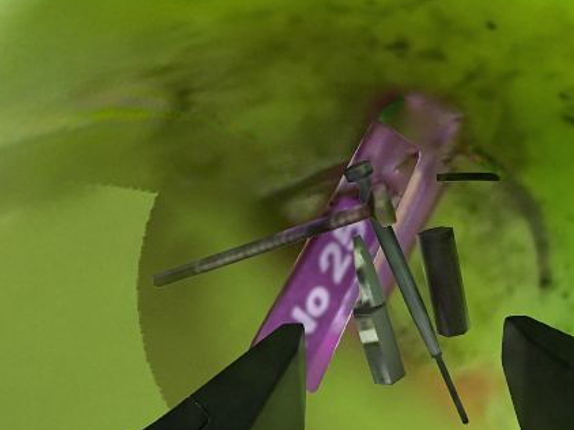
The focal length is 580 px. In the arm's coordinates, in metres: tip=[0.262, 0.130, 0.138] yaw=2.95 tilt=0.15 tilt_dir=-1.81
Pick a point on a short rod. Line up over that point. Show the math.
Short rod: at (449, 304)
Spot straight below the gripper: (384, 283)
Error right in the image ≈ 0.016 m
Error up in the image ≈ -0.003 m
Image right, in the arm's axes = (cos(yaw), sin(yaw)) = (cos(2.95), sin(2.95)) = (-0.982, 0.190)
Image up, in the arm's axes = (-sin(yaw), cos(yaw)) = (-0.190, -0.982)
Move = error right × image right + error up × image up = 0.016 × (-0.982, 0.190) + (-0.003) × (-0.190, -0.982) = (-0.015, 0.006) m
Goal = tip + move = (0.262, 0.130) + (-0.015, 0.006) = (0.247, 0.136) m
Distance to move = √((-0.015)² + 0.006²) = 0.016 m
Lined up already (within 0.02 m)? 0.016 < 0.02, so yes
